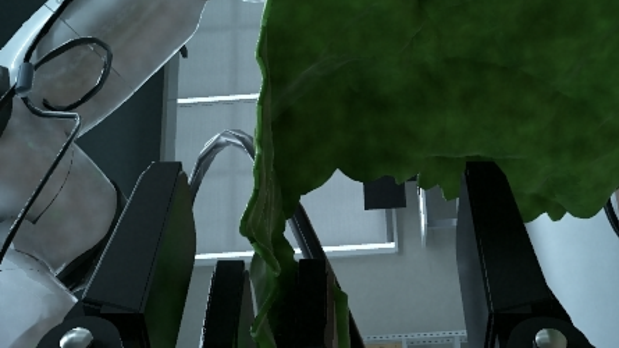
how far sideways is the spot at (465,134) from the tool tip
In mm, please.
30 millimeters right
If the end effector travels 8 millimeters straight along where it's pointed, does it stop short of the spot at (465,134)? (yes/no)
yes
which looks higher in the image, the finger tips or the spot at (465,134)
the spot at (465,134)
